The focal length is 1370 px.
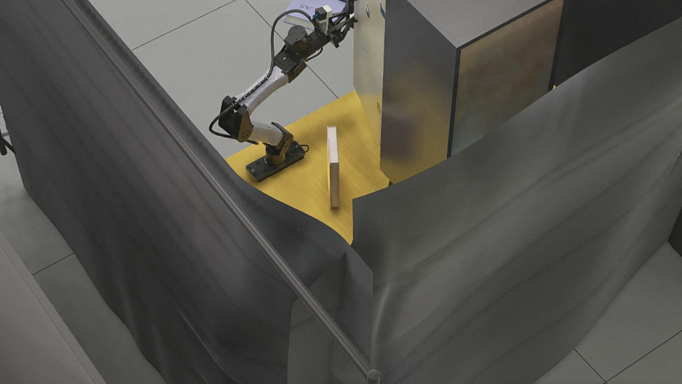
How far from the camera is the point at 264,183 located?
177.90 inches

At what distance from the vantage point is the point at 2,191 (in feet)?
17.842

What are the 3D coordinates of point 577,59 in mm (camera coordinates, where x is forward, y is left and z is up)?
(5392, -931, 523)

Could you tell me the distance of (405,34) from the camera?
3.813 m

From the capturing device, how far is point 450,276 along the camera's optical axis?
143.72 inches

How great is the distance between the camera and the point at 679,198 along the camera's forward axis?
4963mm

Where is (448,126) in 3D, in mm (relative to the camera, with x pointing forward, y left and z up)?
(3856, -303, 184)

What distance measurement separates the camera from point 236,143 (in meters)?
5.591

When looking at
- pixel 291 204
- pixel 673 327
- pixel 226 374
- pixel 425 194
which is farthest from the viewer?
pixel 673 327

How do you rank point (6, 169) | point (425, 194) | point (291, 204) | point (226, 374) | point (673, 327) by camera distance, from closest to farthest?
1. point (425, 194)
2. point (226, 374)
3. point (291, 204)
4. point (673, 327)
5. point (6, 169)

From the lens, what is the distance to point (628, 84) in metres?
3.350

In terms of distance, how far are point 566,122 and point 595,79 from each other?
5.02 inches

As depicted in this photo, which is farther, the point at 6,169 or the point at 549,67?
the point at 6,169

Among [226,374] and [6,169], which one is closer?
[226,374]

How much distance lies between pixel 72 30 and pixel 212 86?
2114 millimetres

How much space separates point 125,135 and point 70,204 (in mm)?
1174

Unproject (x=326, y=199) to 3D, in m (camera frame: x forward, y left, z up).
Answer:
(4.477, 0.047, -0.025)

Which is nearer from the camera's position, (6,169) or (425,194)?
(425,194)

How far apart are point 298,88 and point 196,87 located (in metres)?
0.430

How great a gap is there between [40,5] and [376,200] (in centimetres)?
140.9

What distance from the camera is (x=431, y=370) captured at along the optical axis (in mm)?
4085

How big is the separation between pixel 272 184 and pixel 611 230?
1105mm

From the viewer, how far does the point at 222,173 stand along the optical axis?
3169mm
